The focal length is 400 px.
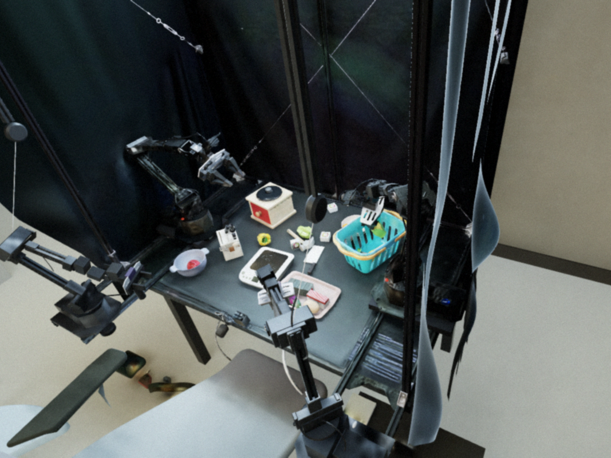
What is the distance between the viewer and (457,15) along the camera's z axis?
1.655 feet

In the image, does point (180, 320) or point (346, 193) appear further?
point (180, 320)

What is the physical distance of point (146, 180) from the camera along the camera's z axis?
1728mm

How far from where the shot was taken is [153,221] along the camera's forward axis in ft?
5.812

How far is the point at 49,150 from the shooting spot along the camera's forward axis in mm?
1309

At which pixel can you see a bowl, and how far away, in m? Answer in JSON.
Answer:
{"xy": [190, 253], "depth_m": 1.623}

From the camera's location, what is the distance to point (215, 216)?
1805 mm

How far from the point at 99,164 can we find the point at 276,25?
2.671ft

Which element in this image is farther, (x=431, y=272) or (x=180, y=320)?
(x=180, y=320)

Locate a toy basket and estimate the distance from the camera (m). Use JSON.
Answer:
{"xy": [343, 232], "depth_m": 1.476}

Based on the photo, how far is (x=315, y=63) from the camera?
1480 millimetres

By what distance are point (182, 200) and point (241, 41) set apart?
2.234 feet

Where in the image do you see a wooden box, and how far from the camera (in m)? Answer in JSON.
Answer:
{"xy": [271, 213], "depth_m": 1.702}

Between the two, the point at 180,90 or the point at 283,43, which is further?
the point at 180,90

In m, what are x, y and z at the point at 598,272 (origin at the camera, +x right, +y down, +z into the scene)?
(1.648, 0.247, 2.152)

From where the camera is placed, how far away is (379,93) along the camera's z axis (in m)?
1.414

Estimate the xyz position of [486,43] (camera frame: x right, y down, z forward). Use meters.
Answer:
(0.530, -0.542, 1.137)

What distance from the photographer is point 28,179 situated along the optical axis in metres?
1.326

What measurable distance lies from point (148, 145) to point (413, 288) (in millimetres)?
1209

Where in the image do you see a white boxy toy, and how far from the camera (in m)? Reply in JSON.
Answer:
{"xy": [233, 250], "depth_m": 1.622}

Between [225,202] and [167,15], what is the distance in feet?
2.639
